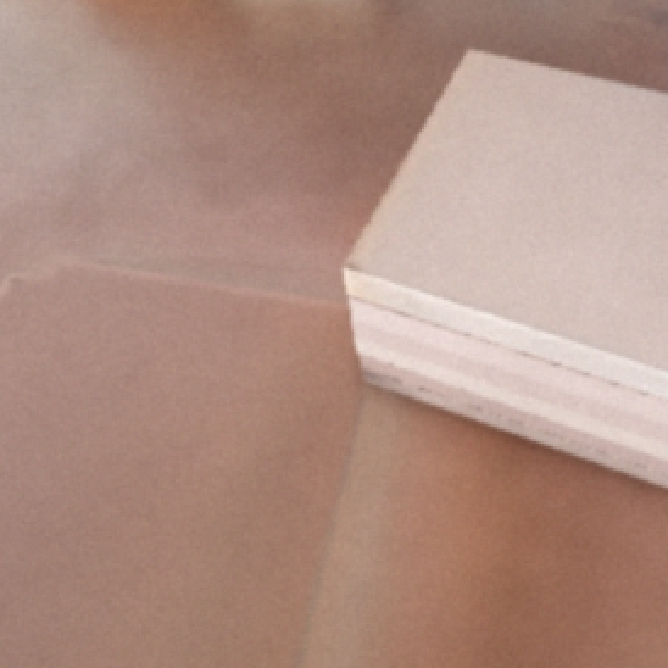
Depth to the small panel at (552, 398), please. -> approx. 13.7 cm
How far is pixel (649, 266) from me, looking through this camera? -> approx. 11.5 cm
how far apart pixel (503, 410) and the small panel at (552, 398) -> approx. 3.1 cm
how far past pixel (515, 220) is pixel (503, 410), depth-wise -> approx. 3.0 cm
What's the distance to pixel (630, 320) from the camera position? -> approx. 10.7 cm
